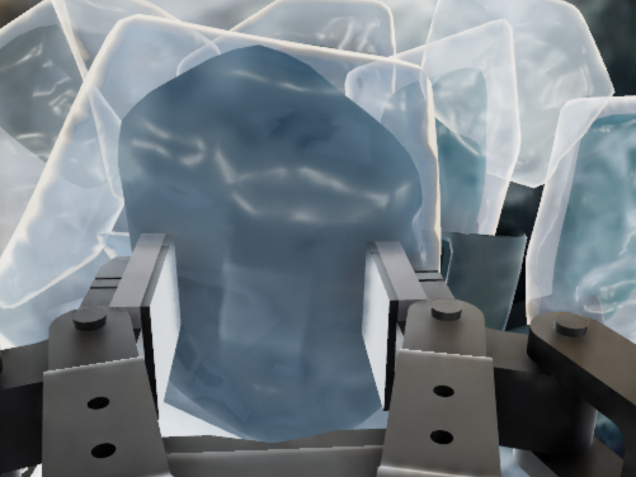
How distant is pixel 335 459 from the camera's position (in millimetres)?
84

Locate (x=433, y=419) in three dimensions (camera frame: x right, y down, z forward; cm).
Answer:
(1.3, 2.0, 8.1)

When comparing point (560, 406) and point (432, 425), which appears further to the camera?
point (560, 406)

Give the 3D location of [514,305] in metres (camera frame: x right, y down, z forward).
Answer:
(0.074, 0.025, 0.274)

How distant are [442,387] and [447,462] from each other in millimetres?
14

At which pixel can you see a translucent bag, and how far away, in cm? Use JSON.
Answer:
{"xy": [592, 255], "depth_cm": 24.4}

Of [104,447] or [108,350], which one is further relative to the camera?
[108,350]

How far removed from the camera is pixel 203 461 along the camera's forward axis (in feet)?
0.28

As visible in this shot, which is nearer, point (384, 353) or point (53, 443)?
point (53, 443)

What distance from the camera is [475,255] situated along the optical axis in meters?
0.24

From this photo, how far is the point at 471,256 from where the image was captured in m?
0.24

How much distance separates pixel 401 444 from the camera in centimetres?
7.7

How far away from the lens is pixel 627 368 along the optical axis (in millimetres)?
101

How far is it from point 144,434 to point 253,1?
201mm

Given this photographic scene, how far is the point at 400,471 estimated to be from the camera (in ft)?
0.23

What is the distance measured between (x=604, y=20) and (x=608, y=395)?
21.0 cm

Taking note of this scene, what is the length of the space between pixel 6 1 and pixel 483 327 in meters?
0.20

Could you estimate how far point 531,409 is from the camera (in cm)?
11.2
